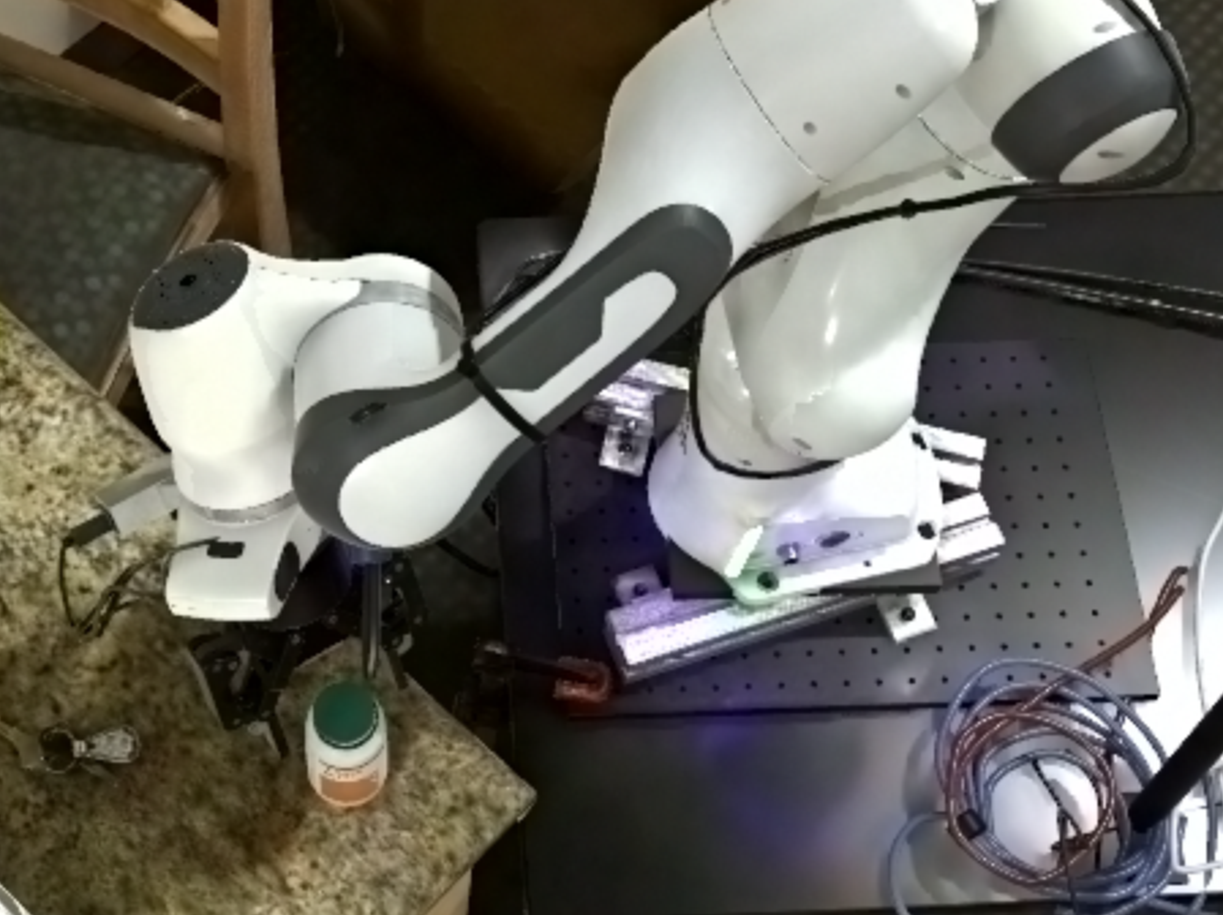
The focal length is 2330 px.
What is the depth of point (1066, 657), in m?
1.787
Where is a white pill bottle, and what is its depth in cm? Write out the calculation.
Location: (333, 780)
Edges: (305, 751), (386, 751)
Span in the image = 386 - 305 = 81 px
Physical span ~ 5.1 cm
Distance from the camera = focal length * physical span / span in the image = 2330 * 5.1 / 81 = 146.7 cm
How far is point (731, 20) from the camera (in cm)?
116.6
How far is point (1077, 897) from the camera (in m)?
1.675
